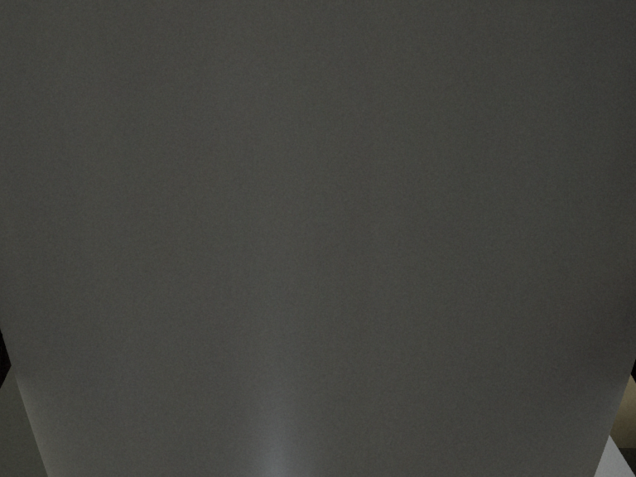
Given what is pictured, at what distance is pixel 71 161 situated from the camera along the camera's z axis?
0.05m

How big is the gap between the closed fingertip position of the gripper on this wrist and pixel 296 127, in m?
0.05

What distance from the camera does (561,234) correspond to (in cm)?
5.2

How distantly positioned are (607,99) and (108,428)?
0.04 m

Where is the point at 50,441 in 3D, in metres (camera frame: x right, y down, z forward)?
(-0.020, 0.015, 0.074)

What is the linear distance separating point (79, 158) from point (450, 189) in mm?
18

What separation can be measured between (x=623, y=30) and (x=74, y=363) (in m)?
0.04

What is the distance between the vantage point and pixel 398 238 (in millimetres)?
49

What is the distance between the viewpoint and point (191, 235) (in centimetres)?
4.9

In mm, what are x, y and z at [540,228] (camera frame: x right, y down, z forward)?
(11, 0, 51)

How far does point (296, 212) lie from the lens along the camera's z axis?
0.156 feet

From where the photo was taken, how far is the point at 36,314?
0.201 feet

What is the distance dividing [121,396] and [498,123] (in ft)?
0.10

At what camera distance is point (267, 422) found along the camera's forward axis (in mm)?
58

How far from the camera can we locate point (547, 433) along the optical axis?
0.07 metres

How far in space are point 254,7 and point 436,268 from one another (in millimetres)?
17

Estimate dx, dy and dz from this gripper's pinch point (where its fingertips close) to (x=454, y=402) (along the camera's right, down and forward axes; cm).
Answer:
(0.8, 1.8, -3.8)

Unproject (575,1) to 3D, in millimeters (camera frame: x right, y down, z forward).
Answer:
(11, -10, 43)

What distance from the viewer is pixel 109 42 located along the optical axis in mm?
43
